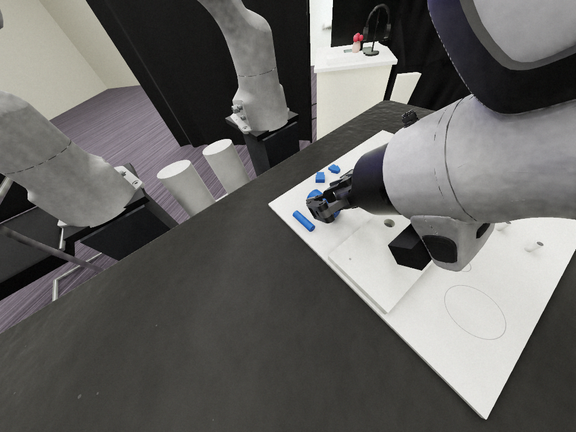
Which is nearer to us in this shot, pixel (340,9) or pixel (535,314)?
pixel (535,314)
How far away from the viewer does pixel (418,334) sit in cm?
22.2
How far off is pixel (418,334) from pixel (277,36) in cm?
173.9
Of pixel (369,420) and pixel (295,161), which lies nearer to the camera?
pixel (369,420)
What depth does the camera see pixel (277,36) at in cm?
125.5
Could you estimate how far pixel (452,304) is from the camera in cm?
23.7
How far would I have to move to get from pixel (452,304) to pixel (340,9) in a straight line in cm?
189.2
